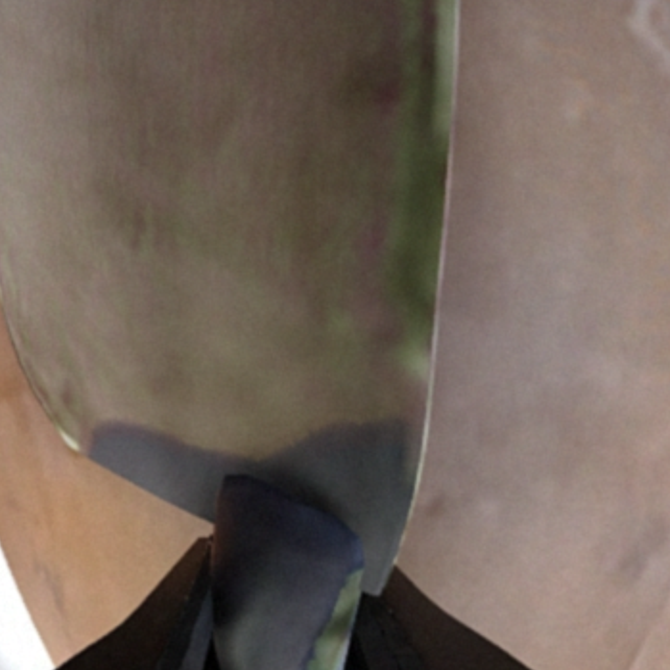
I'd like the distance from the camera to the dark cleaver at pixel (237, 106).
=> 47 mm
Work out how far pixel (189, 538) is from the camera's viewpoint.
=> 103 mm
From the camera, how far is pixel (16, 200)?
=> 79 mm
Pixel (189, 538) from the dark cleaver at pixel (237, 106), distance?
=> 94 mm
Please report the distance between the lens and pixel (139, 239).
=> 62 mm
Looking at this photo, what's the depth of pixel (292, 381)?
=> 54 mm
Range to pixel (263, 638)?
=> 59 mm
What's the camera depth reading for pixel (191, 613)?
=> 55 mm
